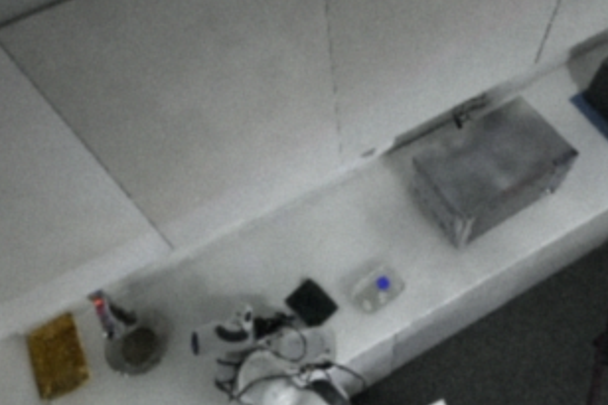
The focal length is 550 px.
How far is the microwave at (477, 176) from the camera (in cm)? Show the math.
Physical size ≈ 49.9 cm
Endpoints: (424, 209), (556, 130)
Size in pixels = √((556 − 424)² + (209 − 130)²) = 154 px
Depth = focal length × physical size ÷ size in pixels = 550 × 49.9 ÷ 154 = 178.2 cm
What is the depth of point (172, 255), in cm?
189.6
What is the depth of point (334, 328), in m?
1.80
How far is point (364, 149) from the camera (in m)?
1.36
